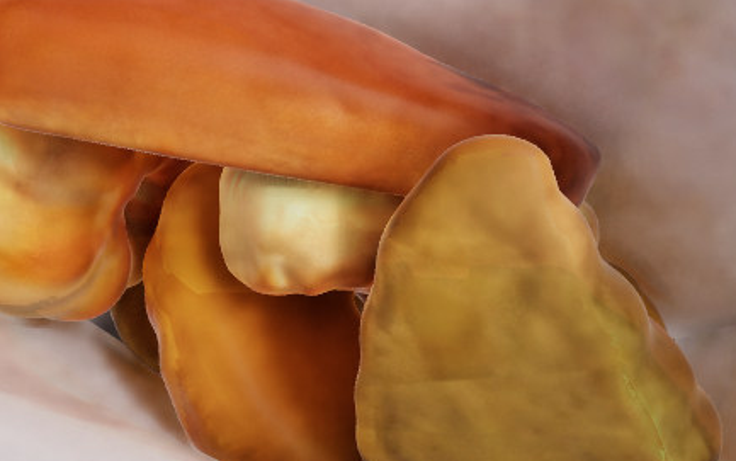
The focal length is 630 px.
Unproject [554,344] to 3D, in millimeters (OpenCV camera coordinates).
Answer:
(33, 20, 107)

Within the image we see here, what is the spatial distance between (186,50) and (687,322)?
191 mm

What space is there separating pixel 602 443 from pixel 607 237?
0.368 feet

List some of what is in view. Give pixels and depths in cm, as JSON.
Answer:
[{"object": "orange brown fake bread", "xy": [34, 46], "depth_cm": 11.4}, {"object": "yellow fake bread", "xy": [510, 385], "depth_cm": 11.6}]

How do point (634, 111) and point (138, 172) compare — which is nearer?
point (634, 111)

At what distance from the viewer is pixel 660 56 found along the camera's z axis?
0.458 ft

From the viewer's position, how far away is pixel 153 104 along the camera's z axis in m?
0.120

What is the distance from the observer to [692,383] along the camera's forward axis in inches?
4.61

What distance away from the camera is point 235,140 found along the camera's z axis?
12.6cm

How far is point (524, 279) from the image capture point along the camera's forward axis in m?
0.104

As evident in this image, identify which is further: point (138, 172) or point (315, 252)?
point (138, 172)

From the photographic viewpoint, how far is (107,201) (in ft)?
0.579

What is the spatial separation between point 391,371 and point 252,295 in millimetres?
56

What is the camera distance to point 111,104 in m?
0.119

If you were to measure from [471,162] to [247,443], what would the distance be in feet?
0.317

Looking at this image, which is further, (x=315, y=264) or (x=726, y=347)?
(x=726, y=347)

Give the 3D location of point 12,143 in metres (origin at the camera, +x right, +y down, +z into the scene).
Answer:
(-0.082, -0.020, 0.156)

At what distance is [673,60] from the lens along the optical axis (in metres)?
0.138
